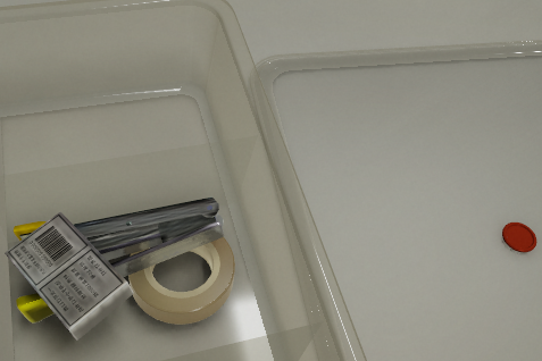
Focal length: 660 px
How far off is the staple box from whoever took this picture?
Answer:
264 millimeters
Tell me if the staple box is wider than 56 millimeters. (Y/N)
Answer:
N
